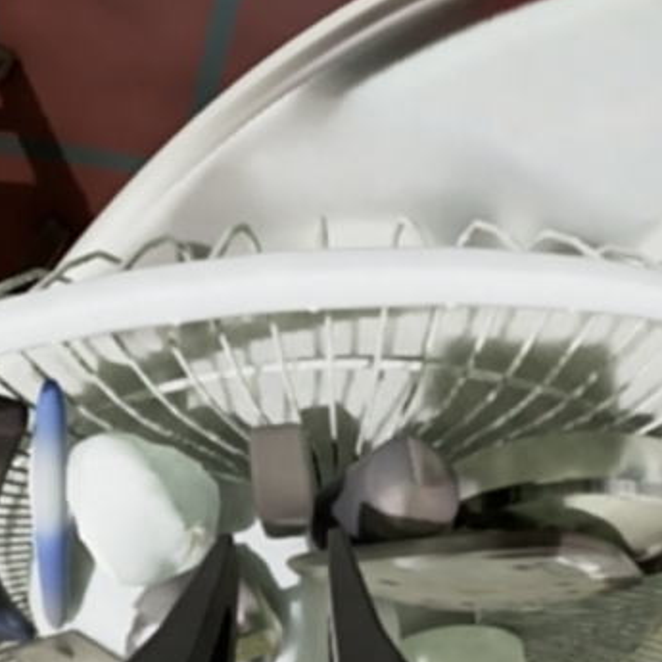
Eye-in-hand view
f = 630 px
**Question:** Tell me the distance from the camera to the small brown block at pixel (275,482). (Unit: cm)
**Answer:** roughly 13.2 cm

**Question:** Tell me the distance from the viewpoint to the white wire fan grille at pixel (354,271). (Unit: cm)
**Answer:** roughly 4.9 cm

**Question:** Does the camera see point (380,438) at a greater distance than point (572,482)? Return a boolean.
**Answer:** true

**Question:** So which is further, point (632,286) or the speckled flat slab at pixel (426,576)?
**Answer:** the speckled flat slab at pixel (426,576)

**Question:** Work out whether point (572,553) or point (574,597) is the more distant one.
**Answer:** point (574,597)

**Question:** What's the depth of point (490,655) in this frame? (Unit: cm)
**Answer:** roughly 22.4 cm

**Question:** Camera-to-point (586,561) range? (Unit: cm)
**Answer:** roughly 13.9 cm

